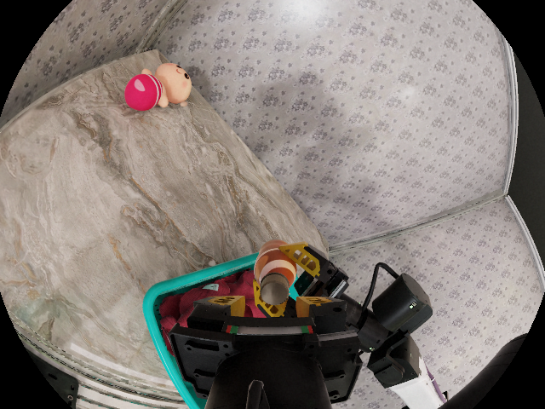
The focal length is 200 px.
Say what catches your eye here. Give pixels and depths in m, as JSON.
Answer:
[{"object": "orange-brown bottle", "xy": [278, 262], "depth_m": 0.224}, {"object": "plush doll", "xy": [152, 94], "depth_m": 0.312}]

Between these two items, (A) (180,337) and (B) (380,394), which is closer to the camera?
(A) (180,337)

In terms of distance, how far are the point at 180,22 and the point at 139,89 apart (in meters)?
0.310

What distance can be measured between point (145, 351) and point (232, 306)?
28.1cm

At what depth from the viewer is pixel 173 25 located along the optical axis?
363mm

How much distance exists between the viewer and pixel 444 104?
14.99 inches

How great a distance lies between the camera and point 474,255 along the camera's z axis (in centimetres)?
48.5

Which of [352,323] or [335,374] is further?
[352,323]

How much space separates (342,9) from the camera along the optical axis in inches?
11.50

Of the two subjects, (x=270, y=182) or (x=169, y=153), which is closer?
(x=169, y=153)

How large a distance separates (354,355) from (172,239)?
36.4 cm

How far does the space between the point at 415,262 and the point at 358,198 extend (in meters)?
0.403

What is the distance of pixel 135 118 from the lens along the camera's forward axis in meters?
0.336

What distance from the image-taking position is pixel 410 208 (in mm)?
711

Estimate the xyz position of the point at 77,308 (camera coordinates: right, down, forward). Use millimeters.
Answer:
(-294, 157, 160)

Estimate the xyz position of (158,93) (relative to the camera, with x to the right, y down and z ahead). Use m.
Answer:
(-0.244, -0.239, 0.328)

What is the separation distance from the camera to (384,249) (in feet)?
2.706

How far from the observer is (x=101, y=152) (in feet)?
0.861
